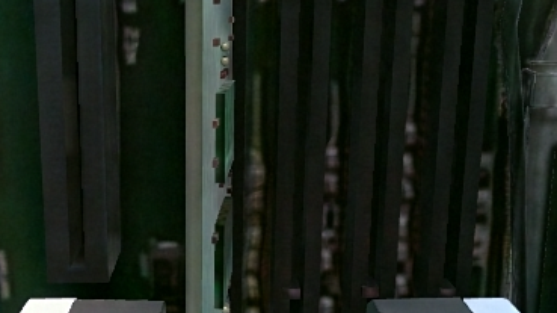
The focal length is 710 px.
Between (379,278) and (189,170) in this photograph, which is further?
(379,278)

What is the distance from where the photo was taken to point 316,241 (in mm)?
94

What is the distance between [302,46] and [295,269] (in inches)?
1.20

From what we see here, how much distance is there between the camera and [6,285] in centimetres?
9.8

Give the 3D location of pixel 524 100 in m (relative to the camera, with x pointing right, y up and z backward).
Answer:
(0.031, 0.007, -0.094)

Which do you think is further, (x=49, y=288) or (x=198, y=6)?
(x=49, y=288)

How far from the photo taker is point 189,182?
62 millimetres

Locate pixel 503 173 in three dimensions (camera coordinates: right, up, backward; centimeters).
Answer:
(3.1, -0.2, -10.0)

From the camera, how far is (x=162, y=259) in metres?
0.099

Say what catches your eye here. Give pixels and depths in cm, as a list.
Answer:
- green ram (203, 309): 6.6 cm

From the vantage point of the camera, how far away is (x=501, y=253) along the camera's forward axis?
10.3 cm

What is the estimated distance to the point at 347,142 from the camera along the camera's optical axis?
0.097 metres

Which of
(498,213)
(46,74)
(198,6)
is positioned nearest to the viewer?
(198,6)

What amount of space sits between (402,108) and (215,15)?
0.105 ft

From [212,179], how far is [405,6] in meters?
0.035

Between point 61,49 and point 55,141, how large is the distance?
0.011 metres

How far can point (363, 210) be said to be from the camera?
0.094 m

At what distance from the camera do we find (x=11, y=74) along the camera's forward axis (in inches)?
3.59
